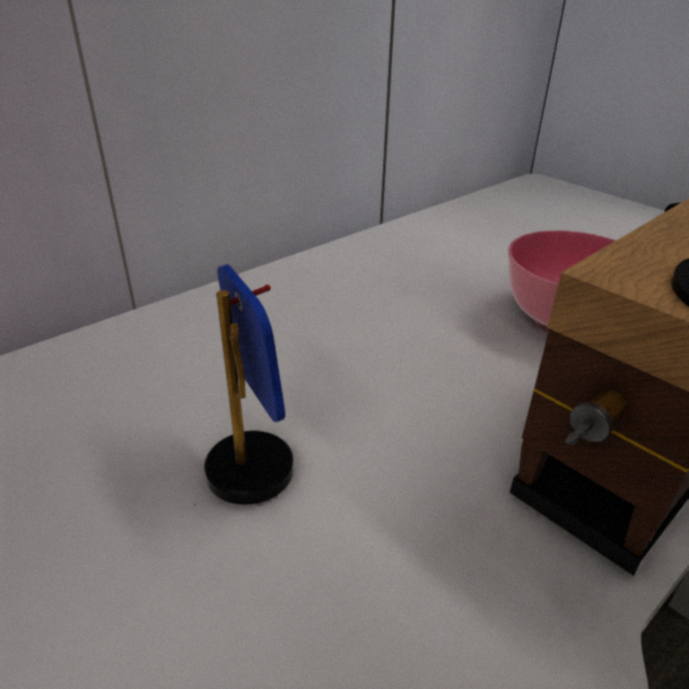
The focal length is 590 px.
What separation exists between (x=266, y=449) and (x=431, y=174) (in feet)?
2.084

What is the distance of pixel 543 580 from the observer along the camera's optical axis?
40.0cm

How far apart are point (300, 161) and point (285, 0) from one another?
184mm

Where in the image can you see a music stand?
(231,480)

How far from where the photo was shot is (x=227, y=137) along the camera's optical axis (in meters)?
0.683

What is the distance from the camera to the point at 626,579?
402mm

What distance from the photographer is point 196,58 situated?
24.40 inches

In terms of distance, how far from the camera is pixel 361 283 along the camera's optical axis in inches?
29.40

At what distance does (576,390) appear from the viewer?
378mm

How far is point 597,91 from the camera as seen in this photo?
39.66 inches

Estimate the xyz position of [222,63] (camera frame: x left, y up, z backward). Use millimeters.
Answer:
(133, 306, -640)

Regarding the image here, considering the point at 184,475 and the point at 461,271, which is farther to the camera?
the point at 461,271

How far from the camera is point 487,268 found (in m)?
0.789

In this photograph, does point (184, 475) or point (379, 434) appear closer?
point (184, 475)

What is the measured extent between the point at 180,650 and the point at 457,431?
28.2 centimetres

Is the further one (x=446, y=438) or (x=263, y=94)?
(x=263, y=94)

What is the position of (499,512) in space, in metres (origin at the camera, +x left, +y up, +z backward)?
(-0.118, -0.128, -0.448)

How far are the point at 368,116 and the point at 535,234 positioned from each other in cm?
29.5
